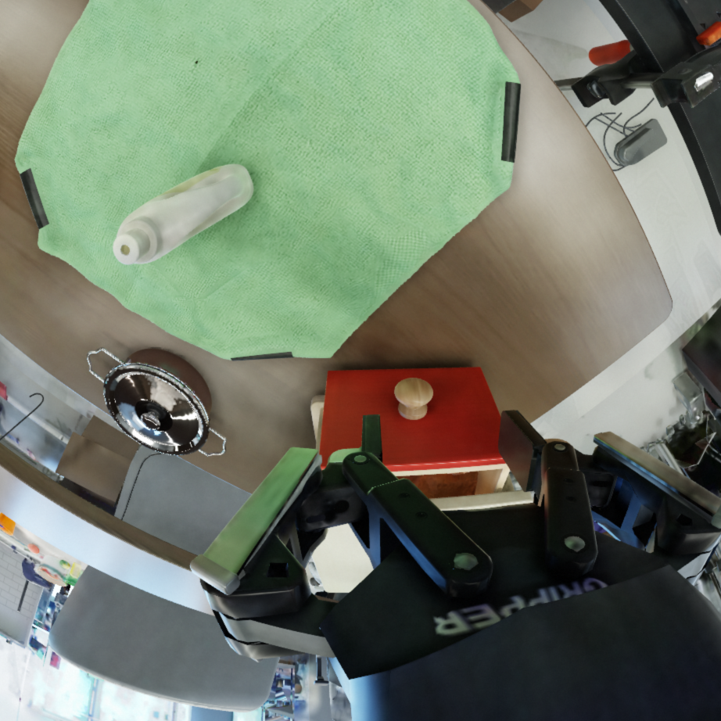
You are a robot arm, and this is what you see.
1. Which one's nearer, the silver pot lid at pixel <138, 410> or the green cloth at pixel <310, 30>? Use a full sentence.
In the comparison between the silver pot lid at pixel <138, 410> and the green cloth at pixel <310, 30>, the closer to the camera is the green cloth.
2. Please compare the metal pot at pixel <159, 360> and the spot at <424, 389> and say which is nearer to the camera. Use a full sentence.
Of the metal pot at pixel <159, 360> and the spot at <424, 389>, the lower depth value goes to the spot at <424, 389>.
3. From this vantage point, how far off is the white detergent bottle at pixel <184, 218>, in centimetres? Use a full sentence.
The distance between the lens and the white detergent bottle at pixel <184, 218> is 13.9 cm.
4. How far back from the lens is the spot at <244, 214>, in centimetres? Use a full sentence.
The camera depth at the spot at <244, 214> is 21.2 cm.
5. I want to know how far the spot at <354, 396> is from the camera. Measure in centimetres. Use a full sentence.
The range from the camera to the spot at <354, 396> is 24.7 cm.
6. How far is the spot at <430, 164> from me, looking through this camera, in centimetres? Use a full sentence.
Measured from the camera, the spot at <430, 164> is 19.1 cm away.
